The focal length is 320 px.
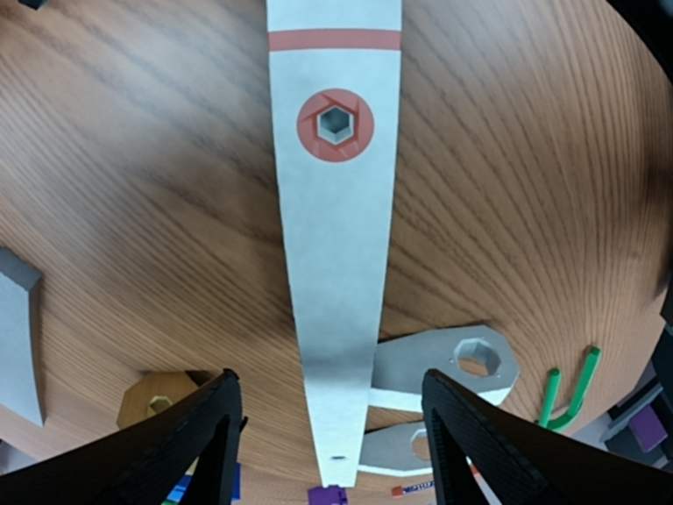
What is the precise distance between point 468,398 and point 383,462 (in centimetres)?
14.6

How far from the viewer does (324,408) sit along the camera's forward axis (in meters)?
0.12

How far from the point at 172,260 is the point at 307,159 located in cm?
6.6

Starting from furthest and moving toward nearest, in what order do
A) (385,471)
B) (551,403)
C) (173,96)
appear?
(551,403), (385,471), (173,96)

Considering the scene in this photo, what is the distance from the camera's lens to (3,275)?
7.5 centimetres

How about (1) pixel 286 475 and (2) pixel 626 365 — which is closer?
(1) pixel 286 475

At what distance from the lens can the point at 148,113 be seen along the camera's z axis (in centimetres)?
7.1

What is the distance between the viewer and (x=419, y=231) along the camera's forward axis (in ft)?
0.34

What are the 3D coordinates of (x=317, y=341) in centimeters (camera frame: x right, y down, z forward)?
(-0.6, 2.7, 9.2)

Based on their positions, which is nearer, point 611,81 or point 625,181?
point 611,81

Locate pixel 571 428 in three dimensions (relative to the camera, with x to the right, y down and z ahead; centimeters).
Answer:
(40.9, 30.6, 38.4)

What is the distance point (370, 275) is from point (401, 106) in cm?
4.7

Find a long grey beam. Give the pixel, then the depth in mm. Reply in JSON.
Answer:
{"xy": [330, 218], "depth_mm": 69}

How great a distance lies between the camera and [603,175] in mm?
101

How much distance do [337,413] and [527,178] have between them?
11.8 centimetres

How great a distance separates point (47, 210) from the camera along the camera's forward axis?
0.08 meters

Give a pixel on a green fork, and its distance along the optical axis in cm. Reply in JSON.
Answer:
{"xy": [594, 358], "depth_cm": 17.9}

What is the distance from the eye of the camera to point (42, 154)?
0.223 feet

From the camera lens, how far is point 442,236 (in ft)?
0.35
